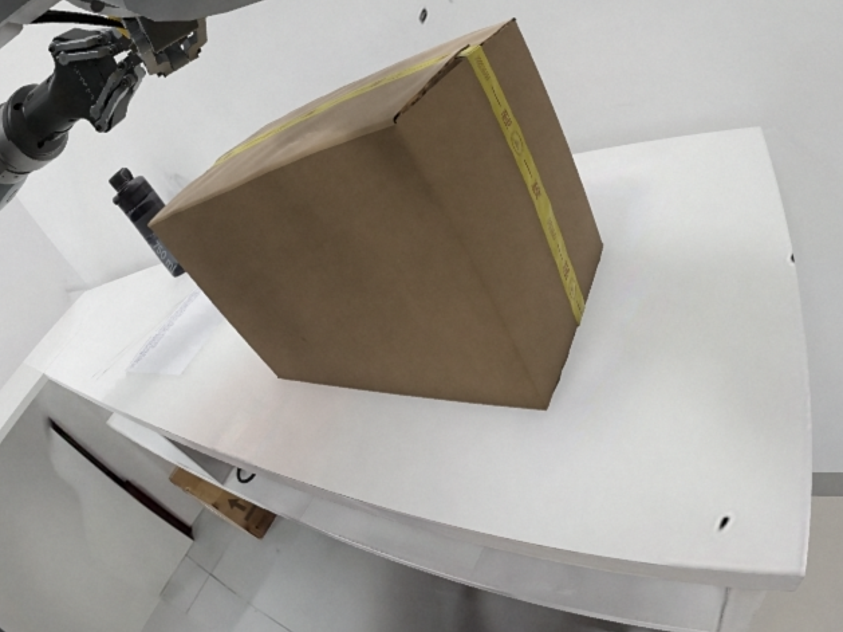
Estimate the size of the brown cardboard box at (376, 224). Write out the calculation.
Actual size ≈ 20.8 cm
Opposite edges: (320, 96), (453, 400)
Size in the image = √((453 - 320)² + (400 - 96)²) = 332 px
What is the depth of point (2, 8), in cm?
6.0
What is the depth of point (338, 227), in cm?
23.4
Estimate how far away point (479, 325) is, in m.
0.24
